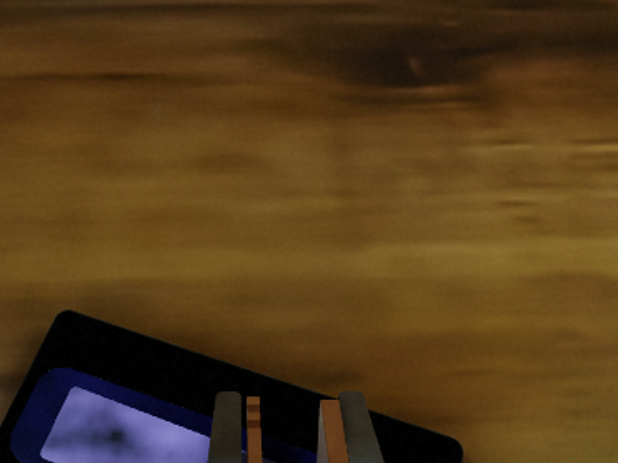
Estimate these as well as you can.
distance from camera to the point at (318, 25) (centimetres) = 23.4
the point at (267, 140) distance from viewpoint (centimetres) = 21.5
depth of the point at (119, 12) (centimetres) = 23.3
camera-nearest of the point at (503, 170) and the point at (513, 450) = point at (513, 450)
lens-to-point at (380, 45) distance (centimetres) = 23.2
dist the point at (210, 209) to the point at (119, 12) (centimetres) = 6.2
est. distance the point at (503, 170) to the point at (267, 140) (centimetres) = 5.2
the point at (210, 209) depth (from camera) (centimetres) = 20.5
